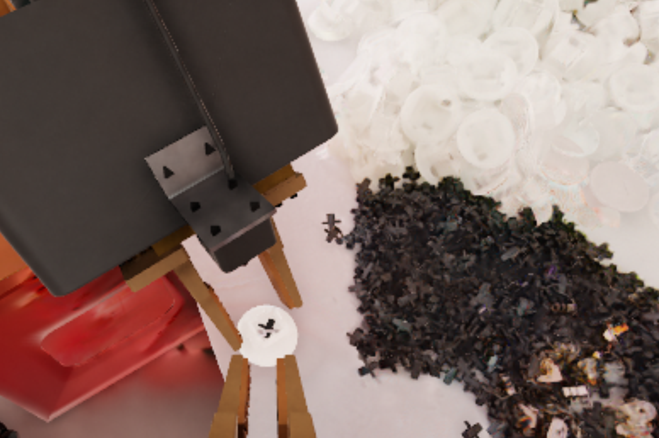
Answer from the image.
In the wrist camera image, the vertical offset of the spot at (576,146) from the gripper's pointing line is 6.4 centimeters up.
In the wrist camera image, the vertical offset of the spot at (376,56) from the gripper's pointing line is 11.3 centimeters up.
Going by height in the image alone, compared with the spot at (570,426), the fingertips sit higher.
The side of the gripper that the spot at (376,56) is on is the right.
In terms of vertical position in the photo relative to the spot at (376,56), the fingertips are further down.
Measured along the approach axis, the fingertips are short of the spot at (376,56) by 17.6 centimeters.
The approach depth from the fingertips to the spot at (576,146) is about 12.9 centimeters.
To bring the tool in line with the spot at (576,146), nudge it right.
